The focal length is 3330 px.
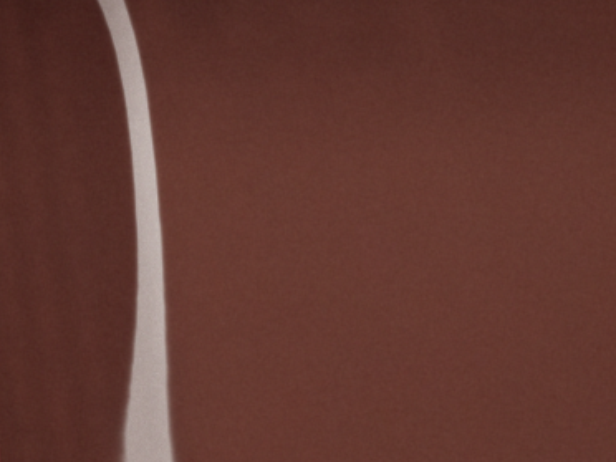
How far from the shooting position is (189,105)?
0.603 m

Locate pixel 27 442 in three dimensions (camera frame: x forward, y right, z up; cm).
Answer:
(56.3, -4.8, -3.6)

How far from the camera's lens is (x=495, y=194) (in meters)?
0.600

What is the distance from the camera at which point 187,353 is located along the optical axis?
22.67 inches

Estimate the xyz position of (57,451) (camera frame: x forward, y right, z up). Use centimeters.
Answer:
(56.3, -4.2, -3.7)

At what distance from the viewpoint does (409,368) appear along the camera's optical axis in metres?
0.580

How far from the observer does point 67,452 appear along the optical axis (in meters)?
0.563

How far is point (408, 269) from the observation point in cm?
59.0

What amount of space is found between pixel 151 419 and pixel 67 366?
1.8 cm

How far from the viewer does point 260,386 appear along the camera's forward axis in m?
0.574

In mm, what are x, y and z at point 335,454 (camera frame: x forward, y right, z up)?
(569, 5, -38)

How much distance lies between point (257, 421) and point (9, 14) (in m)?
0.094

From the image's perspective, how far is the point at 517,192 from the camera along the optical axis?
1.972ft

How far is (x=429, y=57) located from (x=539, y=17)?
0.023 meters

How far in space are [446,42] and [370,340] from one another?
0.066 metres

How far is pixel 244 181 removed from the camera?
596mm
